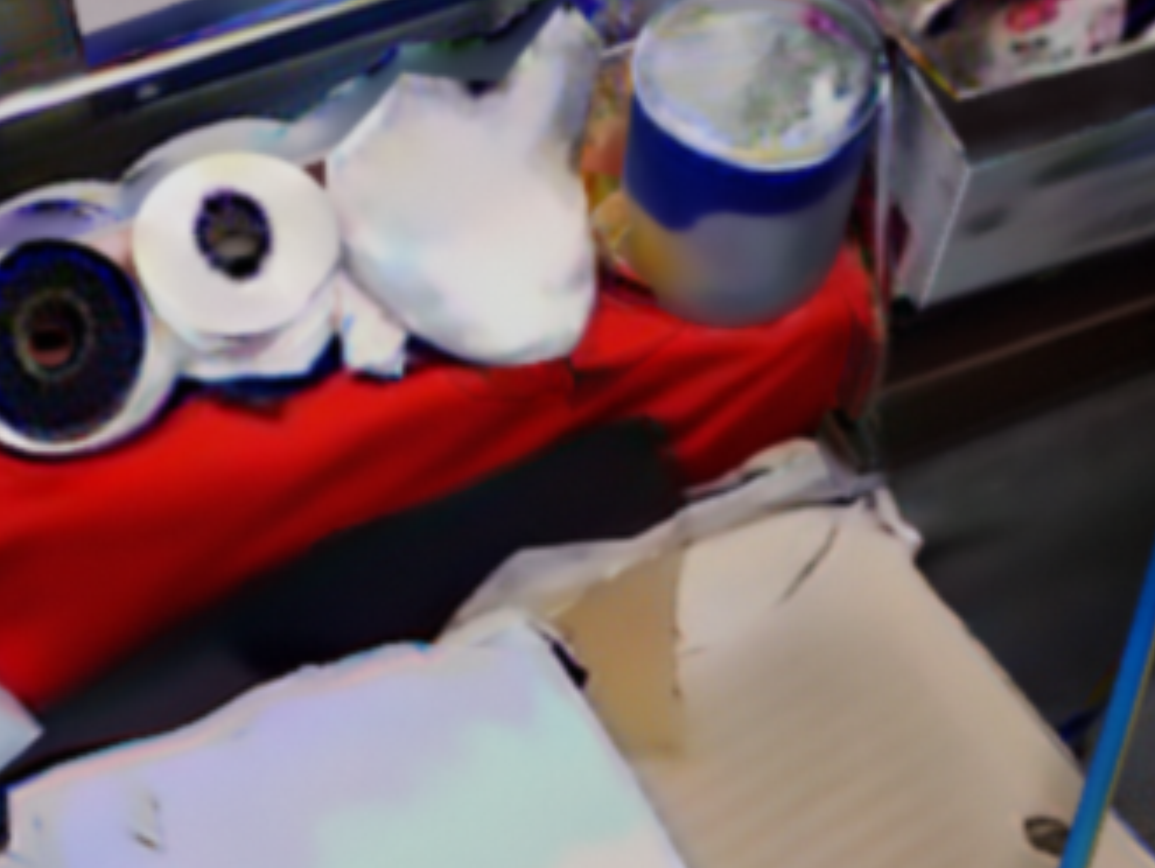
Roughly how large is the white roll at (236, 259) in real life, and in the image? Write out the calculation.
Actual size ≈ 11.0 cm
Opposite edges: (236, 154), (236, 363)
Size in the image = 363 − 154 = 209 px
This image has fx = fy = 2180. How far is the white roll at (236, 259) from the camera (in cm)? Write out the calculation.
Distance from the camera = focal length × actual size / size in the image = 2180 × 11.0 / 209 = 114.7 cm
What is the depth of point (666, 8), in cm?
104.7
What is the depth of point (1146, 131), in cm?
104.0
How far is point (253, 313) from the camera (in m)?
1.076
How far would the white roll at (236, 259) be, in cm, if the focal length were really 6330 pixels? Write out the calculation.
Distance from the camera = focal length × actual size / size in the image = 6330 × 11.0 / 209 = 333.2 cm
